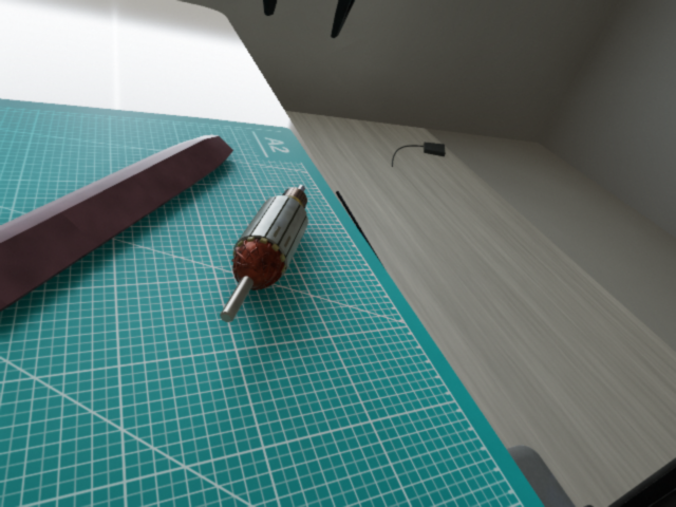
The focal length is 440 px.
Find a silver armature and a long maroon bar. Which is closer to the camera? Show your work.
Silver armature: at (276, 236), depth: about 24.1 cm
Long maroon bar: at (32, 262), depth: about 20.5 cm
Comparison: 20.5 < 24.1
Closer to the camera: long maroon bar
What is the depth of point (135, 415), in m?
0.174
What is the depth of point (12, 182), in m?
0.264
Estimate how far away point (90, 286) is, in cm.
21.8
